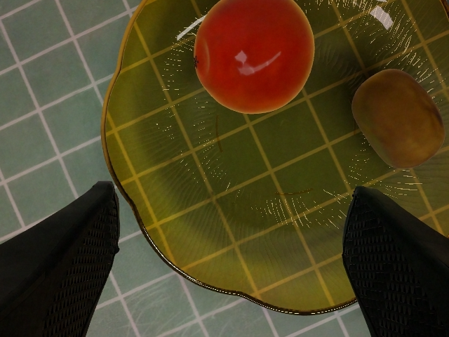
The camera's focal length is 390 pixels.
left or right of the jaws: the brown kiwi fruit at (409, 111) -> right
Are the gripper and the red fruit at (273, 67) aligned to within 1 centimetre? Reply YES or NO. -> NO.
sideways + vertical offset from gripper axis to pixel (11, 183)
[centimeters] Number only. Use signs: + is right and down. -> [-17.0, 8.2]
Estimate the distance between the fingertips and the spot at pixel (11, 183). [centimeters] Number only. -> 24.2
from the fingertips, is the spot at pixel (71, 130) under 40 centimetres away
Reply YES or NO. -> YES.
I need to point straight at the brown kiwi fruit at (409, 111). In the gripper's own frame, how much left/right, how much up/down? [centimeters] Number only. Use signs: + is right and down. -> [10.5, 1.2]
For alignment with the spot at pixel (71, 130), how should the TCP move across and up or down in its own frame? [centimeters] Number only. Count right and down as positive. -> [-12.4, 4.6]
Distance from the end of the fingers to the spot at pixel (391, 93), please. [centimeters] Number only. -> 16.0
